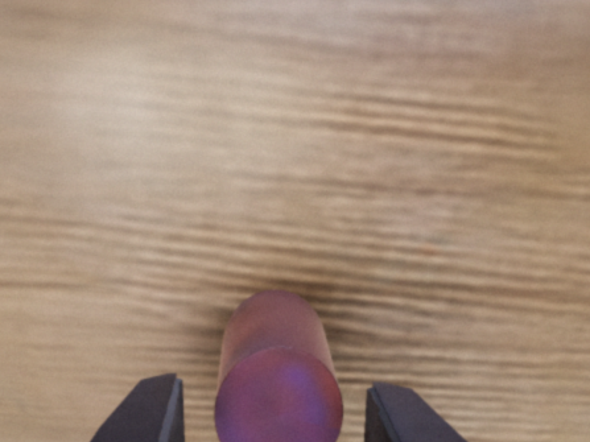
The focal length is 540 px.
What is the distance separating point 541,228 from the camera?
7.31 inches

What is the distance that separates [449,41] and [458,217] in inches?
2.21

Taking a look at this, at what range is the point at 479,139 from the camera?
17.6 centimetres

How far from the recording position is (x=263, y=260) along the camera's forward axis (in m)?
0.182

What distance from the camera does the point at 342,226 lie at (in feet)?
0.592

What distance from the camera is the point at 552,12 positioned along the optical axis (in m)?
0.167

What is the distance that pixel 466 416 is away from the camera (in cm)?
20.3

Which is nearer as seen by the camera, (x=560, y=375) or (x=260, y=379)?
(x=260, y=379)

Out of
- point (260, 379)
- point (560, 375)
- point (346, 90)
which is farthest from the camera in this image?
point (560, 375)

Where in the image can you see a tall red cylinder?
[265,358]

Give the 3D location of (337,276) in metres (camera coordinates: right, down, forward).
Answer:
(0.014, 0.018, 0.185)

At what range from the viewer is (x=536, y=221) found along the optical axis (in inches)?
7.28

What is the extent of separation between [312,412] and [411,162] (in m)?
0.082

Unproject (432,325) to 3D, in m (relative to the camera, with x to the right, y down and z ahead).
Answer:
(0.047, 0.035, 0.192)

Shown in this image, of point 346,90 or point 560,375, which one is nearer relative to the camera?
point 346,90

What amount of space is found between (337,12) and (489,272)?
0.325 ft

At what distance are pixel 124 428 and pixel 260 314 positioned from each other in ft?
0.184

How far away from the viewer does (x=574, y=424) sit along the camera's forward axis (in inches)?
8.13
